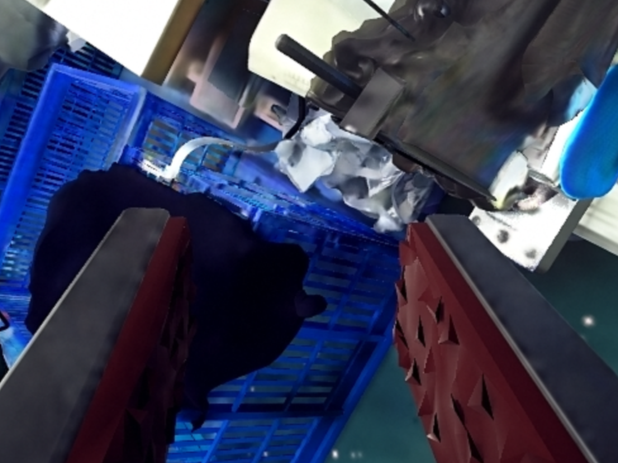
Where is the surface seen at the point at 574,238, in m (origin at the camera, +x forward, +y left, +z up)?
(1.237, -0.548, -0.014)

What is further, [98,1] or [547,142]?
[98,1]

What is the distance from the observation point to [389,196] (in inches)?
48.34

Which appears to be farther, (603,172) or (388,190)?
(388,190)

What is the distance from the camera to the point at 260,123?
6.626 ft

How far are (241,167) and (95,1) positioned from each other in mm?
862

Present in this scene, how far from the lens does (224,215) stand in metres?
1.055

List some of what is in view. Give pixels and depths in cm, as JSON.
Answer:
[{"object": "blue crate", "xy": [299, 216], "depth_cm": 123.7}]

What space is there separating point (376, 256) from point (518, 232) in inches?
34.86

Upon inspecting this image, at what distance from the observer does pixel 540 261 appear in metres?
0.447

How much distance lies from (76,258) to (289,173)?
19.68 inches

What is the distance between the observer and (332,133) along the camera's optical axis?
47.99 inches

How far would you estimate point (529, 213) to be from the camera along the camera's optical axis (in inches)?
17.37

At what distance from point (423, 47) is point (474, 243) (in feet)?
0.767

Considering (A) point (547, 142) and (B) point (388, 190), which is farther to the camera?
(B) point (388, 190)

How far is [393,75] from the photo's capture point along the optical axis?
0.264m

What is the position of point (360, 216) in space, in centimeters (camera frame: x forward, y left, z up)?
(165.9, -14.3, 4.1)

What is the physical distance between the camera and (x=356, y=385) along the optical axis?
1516mm
